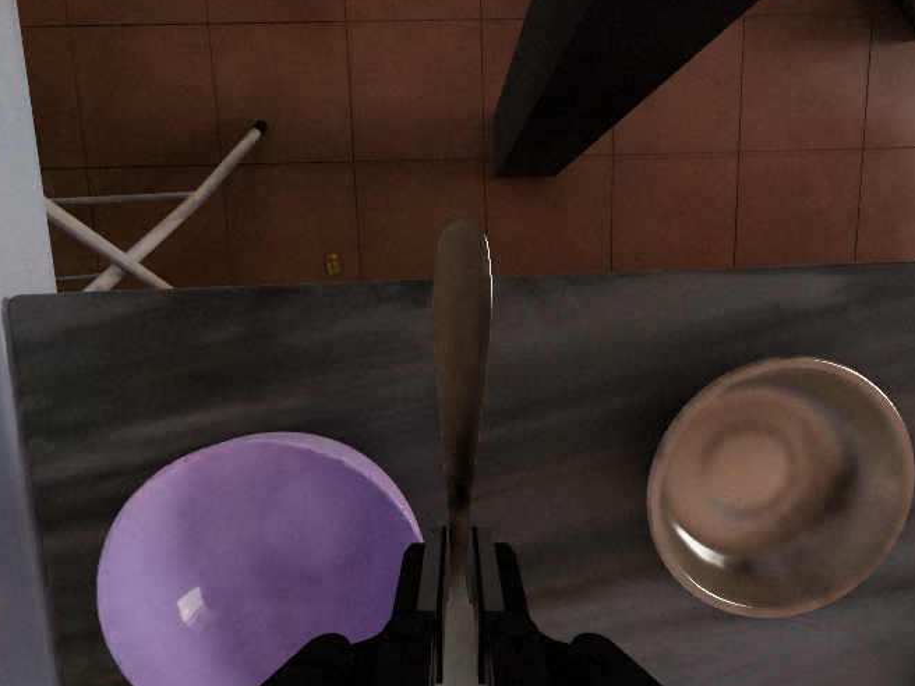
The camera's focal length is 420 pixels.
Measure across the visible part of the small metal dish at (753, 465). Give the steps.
Physical size ≈ 15.2 cm
Edges: (682, 584), (878, 388)
Apparent size = √((878 - 682)² + (584 - 388)²) = 277 px
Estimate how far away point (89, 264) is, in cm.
96.9
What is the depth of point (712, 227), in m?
1.003
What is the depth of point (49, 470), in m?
0.250
